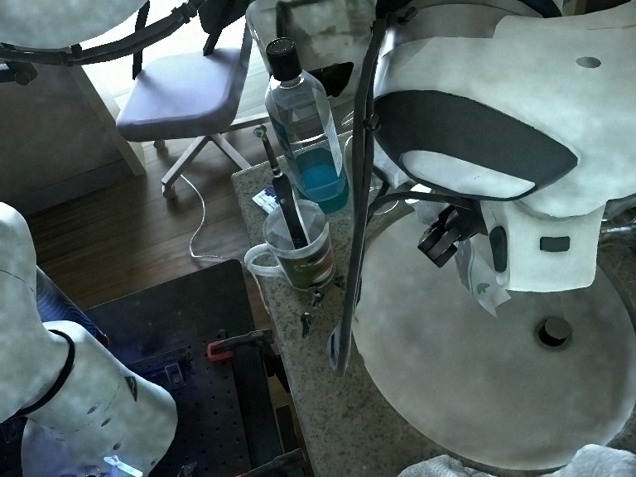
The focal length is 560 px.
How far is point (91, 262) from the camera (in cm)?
212.4
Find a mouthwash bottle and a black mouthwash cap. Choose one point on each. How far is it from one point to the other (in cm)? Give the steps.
Mouthwash bottle: pixel (299, 124), depth ≈ 75.8 cm
Black mouthwash cap: pixel (283, 56), depth ≈ 72.4 cm
Offset across the image ≈ 8.3 cm
Depth offset = 75.8 − 72.4 = 3.4 cm
Distance = √(offset across the image² + depth offset²) = √(8.3² + 3.4²) = 9.0 cm
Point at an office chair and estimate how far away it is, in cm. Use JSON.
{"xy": [203, 84], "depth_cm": 201.6}
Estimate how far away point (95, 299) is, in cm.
200.1
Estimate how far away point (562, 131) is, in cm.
26.7
